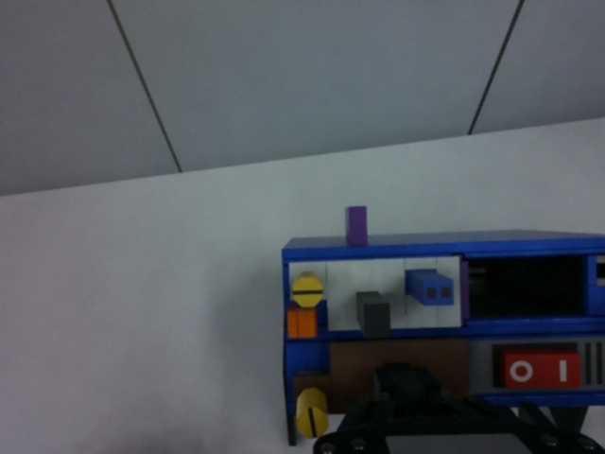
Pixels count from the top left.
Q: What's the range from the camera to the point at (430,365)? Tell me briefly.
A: Roughly 18.4 cm from the viewpoint.
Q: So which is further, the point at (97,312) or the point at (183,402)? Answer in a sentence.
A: The point at (97,312), it's more distant.
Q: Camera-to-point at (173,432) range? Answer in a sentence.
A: It's 27.1 cm away.
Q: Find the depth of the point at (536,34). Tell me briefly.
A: Depth: 39.6 cm.
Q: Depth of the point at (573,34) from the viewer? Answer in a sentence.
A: Its depth is about 40.2 cm.
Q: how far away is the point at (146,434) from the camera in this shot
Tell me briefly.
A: Roughly 27.1 cm from the viewpoint.
